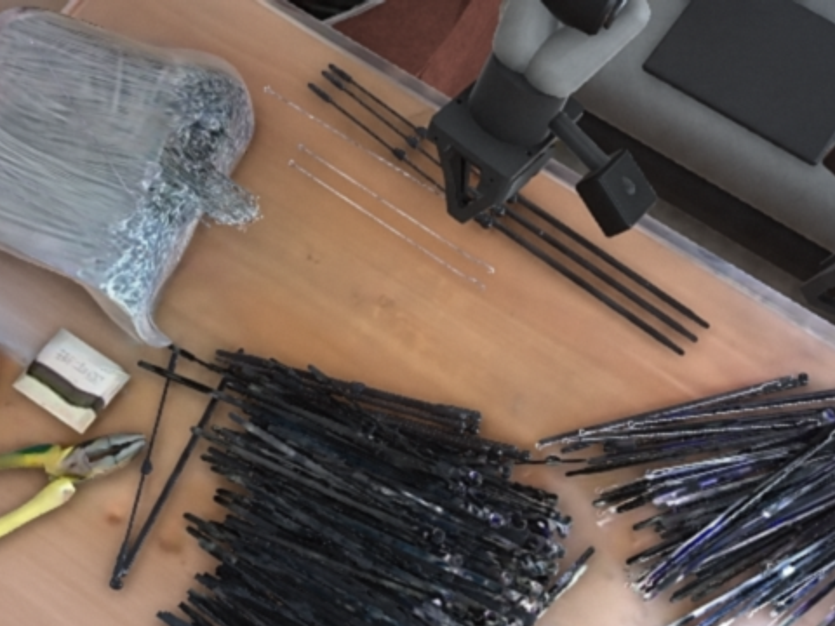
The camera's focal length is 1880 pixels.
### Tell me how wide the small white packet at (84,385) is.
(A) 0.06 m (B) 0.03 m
A

